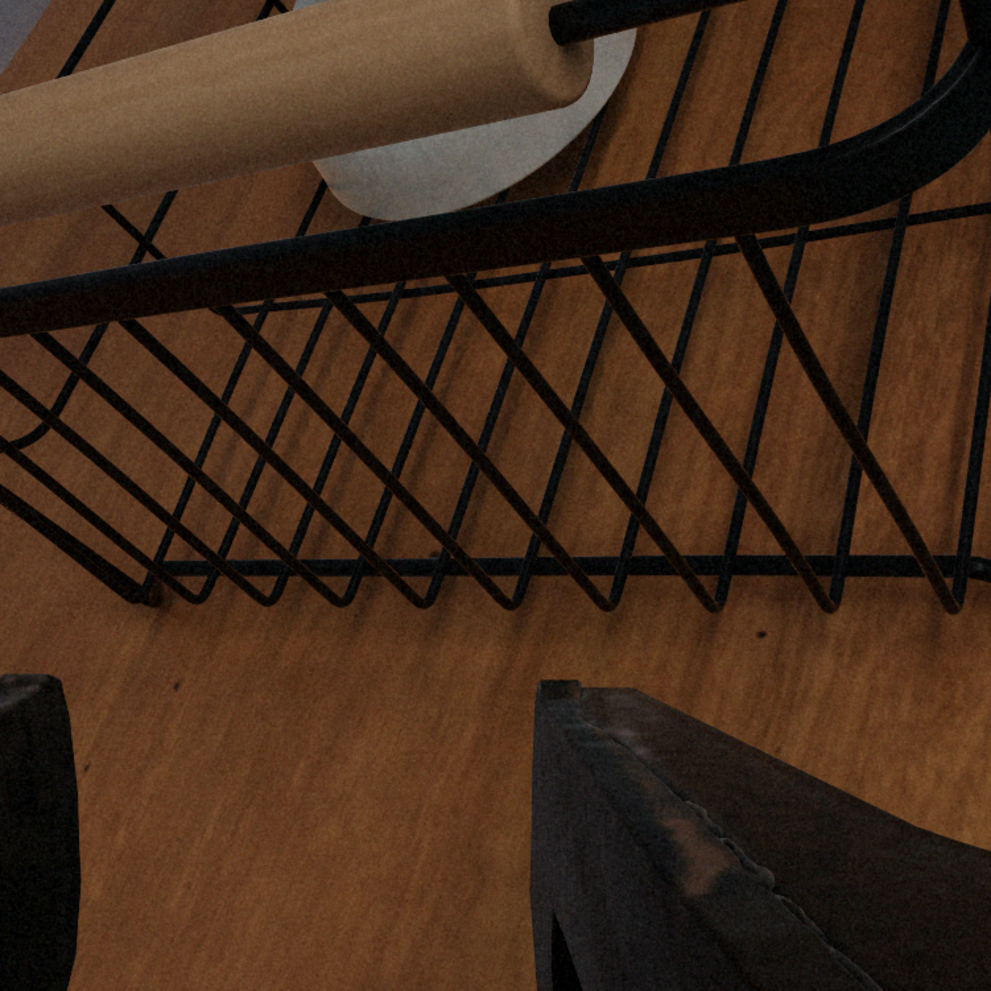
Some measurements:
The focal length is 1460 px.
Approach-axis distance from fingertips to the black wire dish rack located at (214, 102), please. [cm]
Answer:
12.8 centimeters
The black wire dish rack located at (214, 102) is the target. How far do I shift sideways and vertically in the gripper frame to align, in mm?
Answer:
Left: 25 millimeters, up: 23 millimeters
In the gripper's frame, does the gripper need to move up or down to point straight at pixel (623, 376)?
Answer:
Down
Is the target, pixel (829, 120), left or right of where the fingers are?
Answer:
Right
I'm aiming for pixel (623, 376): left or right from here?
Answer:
Right
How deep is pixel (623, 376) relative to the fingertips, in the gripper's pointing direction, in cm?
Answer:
33.4 centimeters
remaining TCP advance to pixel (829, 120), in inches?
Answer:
13.2 inches
